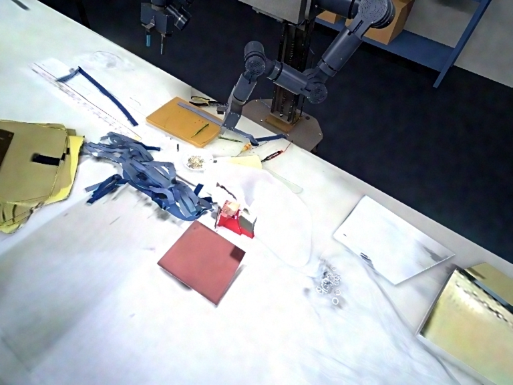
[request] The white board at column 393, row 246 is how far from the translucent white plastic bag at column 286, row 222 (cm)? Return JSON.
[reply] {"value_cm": 35.4}
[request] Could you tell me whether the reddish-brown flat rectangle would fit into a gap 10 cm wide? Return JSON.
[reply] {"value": false}
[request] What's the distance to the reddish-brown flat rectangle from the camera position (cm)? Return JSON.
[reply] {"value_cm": 99.3}
